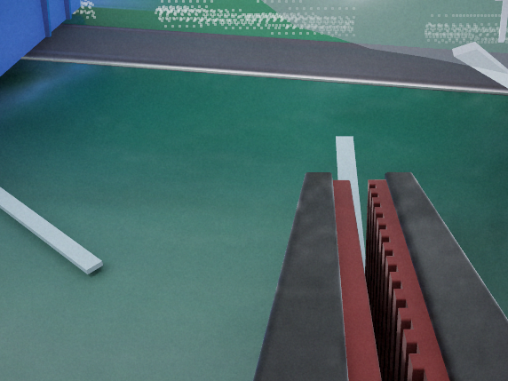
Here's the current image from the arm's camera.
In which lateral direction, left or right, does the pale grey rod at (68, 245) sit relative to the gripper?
It's left for the pale grey rod at (68, 245).

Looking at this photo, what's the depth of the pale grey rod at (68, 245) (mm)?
The camera is 154 millimetres from the pale grey rod at (68, 245).

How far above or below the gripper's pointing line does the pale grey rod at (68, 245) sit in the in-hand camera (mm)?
Estimate: 21 millimetres down.

